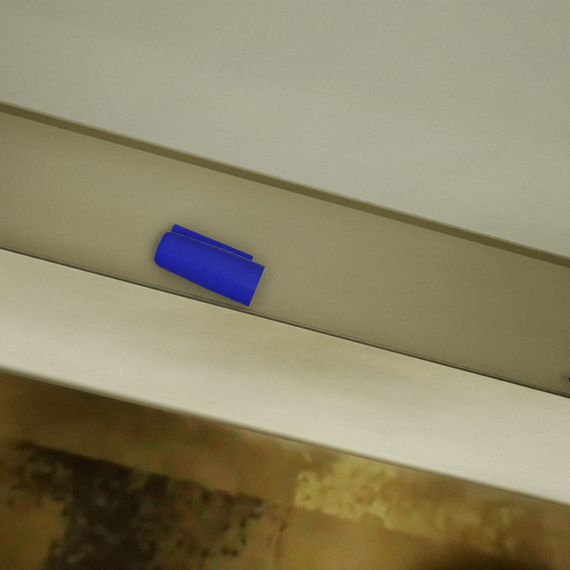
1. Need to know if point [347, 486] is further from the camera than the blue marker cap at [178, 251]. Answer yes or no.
Yes
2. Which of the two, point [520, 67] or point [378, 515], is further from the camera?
Point [378, 515]
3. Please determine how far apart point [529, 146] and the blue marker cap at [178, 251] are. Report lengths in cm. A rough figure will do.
12 cm
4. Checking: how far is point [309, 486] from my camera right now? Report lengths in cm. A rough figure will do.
101 cm
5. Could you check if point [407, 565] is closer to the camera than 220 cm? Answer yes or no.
Yes
